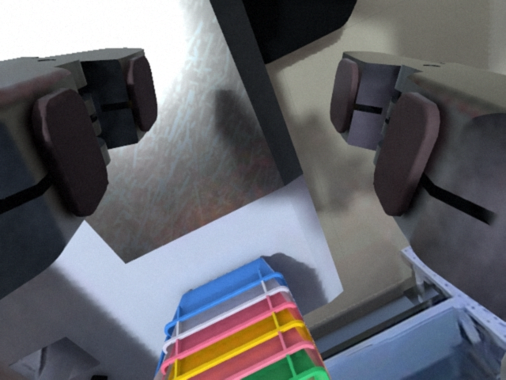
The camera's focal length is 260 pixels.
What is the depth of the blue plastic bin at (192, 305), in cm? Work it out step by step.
Actual span ≈ 16.7 cm
Edges: (173, 316), (276, 272)
Apparent span = √((276 − 173)² + (316 − 272)²) = 112 px
Distance = focal length × actual span ÷ apparent span = 260 × 16.7 ÷ 112 = 38.8 cm
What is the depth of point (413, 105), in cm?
6.1
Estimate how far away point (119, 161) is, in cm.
32.6
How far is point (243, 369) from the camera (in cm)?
28.3
